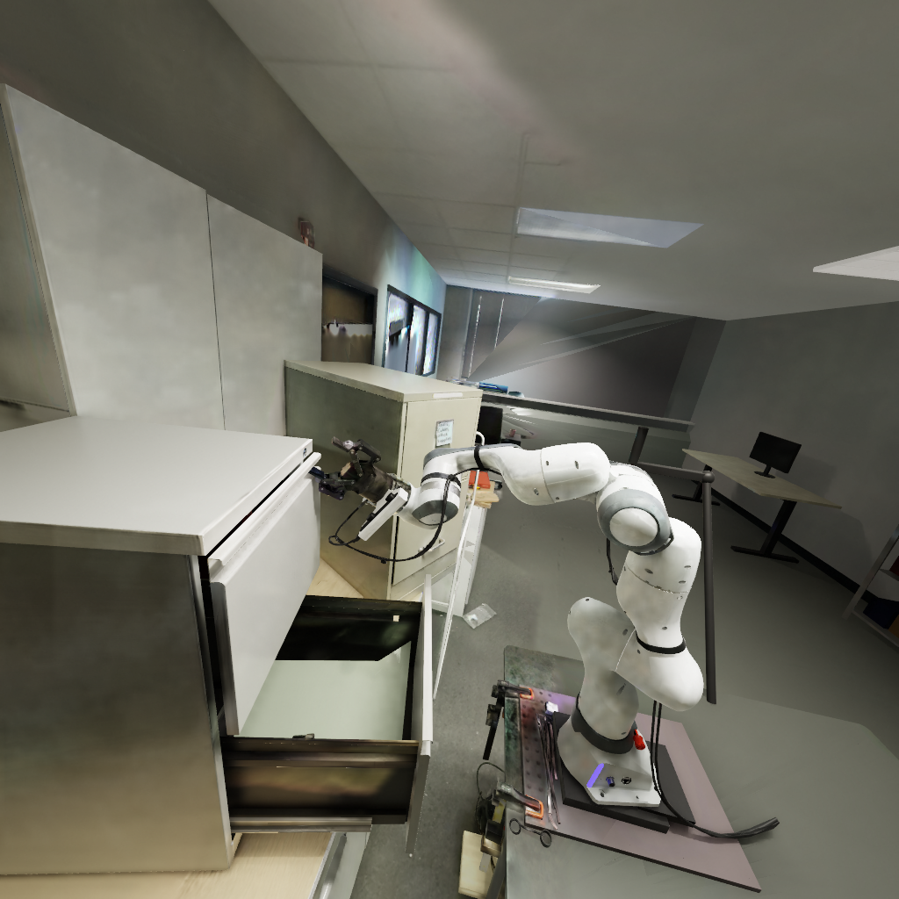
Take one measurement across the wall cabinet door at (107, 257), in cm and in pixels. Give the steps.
True span ≈ 39.8 cm
Endpoints: (38, 273), (208, 235)
Apparent span = √((208 − 38)² + (273 − 235)²) = 174 px
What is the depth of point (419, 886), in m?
1.160
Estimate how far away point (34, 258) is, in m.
0.601
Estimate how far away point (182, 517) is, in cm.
40.1
